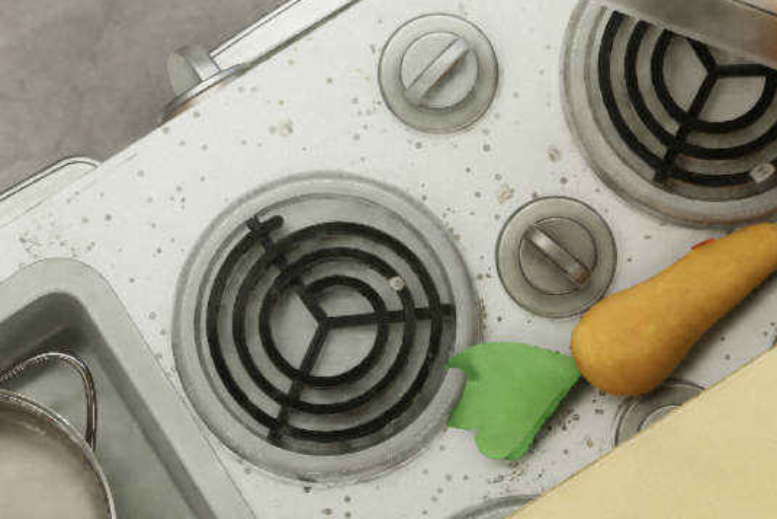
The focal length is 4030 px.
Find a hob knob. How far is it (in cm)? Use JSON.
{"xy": [443, 64], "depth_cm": 175.8}
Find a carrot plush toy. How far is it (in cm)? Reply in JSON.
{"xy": [519, 401], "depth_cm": 174.4}
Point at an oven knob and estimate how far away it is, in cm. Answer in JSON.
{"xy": [192, 67], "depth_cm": 181.6}
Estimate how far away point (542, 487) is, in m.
1.752
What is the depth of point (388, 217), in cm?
176.4
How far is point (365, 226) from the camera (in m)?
1.752
